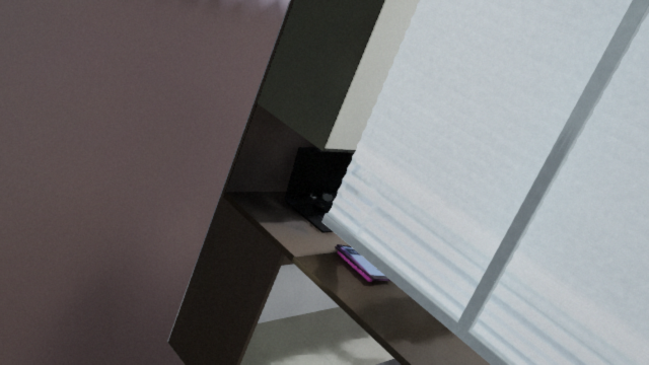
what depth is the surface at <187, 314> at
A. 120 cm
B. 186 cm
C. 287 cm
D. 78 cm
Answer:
C. 287 cm
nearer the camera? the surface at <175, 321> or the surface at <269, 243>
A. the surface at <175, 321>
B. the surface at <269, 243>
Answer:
B. the surface at <269, 243>
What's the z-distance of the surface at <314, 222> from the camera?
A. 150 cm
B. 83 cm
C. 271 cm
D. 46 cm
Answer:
C. 271 cm
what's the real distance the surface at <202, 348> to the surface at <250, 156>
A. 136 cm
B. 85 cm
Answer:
B. 85 cm
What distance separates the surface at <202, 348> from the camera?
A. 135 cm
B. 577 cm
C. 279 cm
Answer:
C. 279 cm
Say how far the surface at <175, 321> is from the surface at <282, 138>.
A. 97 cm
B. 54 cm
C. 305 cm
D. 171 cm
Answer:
A. 97 cm
